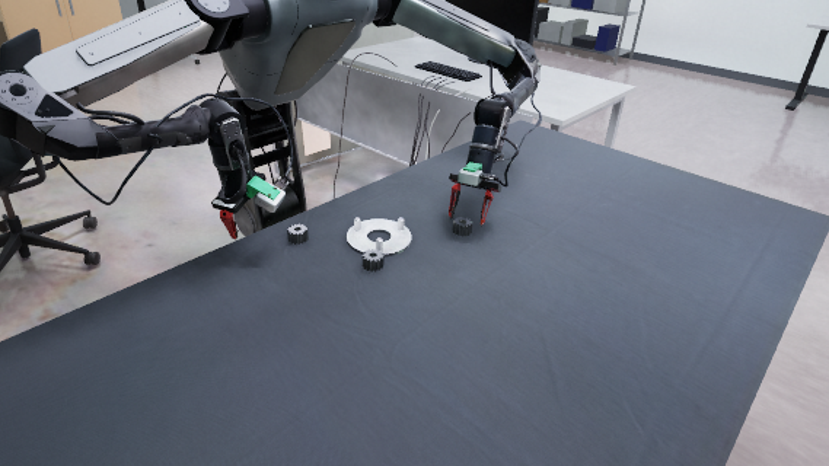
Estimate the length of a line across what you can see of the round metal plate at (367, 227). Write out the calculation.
True size ~ 13.4 cm
Edges: (346, 237), (410, 237)
Apparent size = 410 - 346 = 64 px
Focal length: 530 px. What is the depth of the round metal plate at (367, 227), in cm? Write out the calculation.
Depth = focal length * true size / apparent size = 530 * 13.4 / 64 = 111.0 cm
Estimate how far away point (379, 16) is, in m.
1.25
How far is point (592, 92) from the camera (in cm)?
258.3
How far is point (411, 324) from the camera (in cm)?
89.9
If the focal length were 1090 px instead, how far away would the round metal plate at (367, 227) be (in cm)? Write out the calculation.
Depth = focal length * true size / apparent size = 1090 * 13.4 / 64 = 228.2 cm
